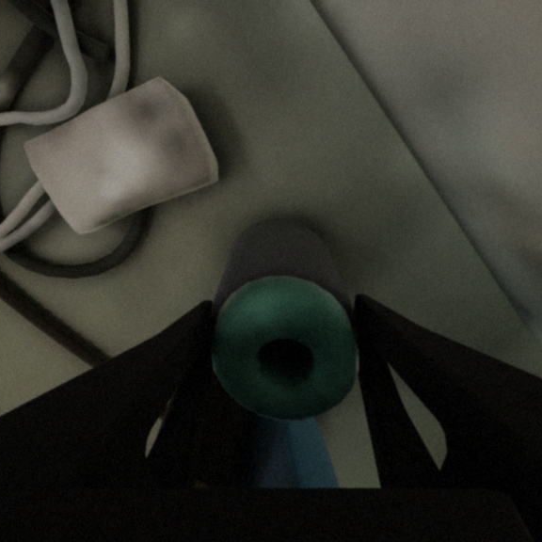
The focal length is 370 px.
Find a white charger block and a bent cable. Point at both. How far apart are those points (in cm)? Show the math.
White charger block: pixel (116, 142), depth ≈ 15.7 cm
Bent cable: pixel (77, 89), depth ≈ 16.7 cm
Difference across the image ≈ 3.4 cm
Depth difference = 16.7 - 15.7 = 1.0 cm
Total distance = sqrt(difference across the image^2 + depth difference^2) = sqrt(3.4^2 + 1.0^2) = 3.5 cm
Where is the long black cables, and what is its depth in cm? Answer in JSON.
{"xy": [1, 289], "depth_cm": 20.0}
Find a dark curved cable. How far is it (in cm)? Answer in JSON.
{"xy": [29, 46], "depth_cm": 16.9}
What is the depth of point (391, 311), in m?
0.10
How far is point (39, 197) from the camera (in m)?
0.19
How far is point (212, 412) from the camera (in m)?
0.16
